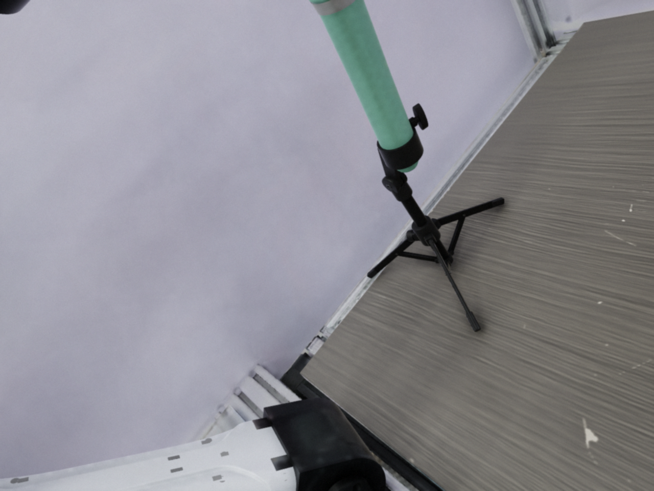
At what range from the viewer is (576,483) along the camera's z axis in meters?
0.372

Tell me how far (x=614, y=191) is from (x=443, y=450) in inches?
12.90

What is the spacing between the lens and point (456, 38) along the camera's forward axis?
2.568 ft

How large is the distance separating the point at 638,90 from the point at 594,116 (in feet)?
0.188

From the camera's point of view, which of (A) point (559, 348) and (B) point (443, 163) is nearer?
(A) point (559, 348)

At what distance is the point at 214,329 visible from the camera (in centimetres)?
63.8

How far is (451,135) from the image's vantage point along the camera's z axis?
2.682 feet

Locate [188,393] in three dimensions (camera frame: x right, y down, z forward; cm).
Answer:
(-17.6, 18.7, 63.4)

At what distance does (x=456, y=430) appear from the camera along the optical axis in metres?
0.454

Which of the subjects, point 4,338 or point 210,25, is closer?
point 4,338

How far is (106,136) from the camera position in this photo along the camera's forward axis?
524 millimetres

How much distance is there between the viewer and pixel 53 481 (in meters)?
0.279

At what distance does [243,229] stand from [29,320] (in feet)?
0.831

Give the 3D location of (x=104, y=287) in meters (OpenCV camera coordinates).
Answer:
(-0.246, 0.046, 0.552)

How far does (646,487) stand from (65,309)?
54.4 cm

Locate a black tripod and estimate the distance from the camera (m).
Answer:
(393, 159), 0.446 m

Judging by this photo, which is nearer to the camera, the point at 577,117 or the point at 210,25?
the point at 210,25

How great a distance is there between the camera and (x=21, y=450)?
535 millimetres
